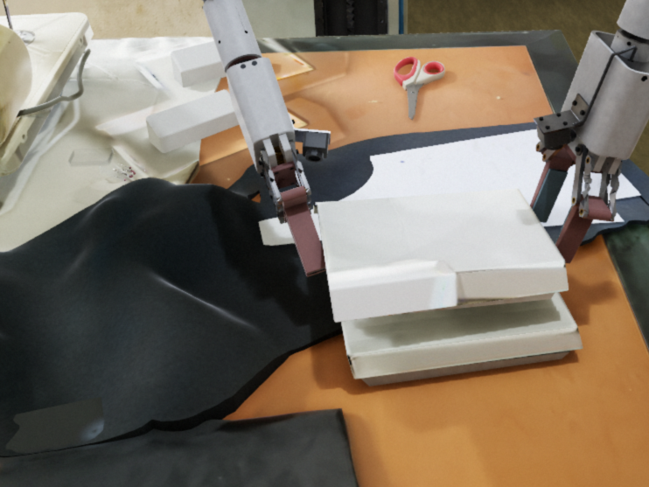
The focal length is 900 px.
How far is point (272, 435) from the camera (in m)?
0.737
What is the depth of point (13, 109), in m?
0.960
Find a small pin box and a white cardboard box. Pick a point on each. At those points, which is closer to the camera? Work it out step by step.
Small pin box: at (124, 165), depth ≈ 109.9 cm
White cardboard box: at (500, 260), depth ≈ 78.2 cm
Compare the depths: 78.2 < 109.9
Closer to the camera: white cardboard box
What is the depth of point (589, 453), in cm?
72.3
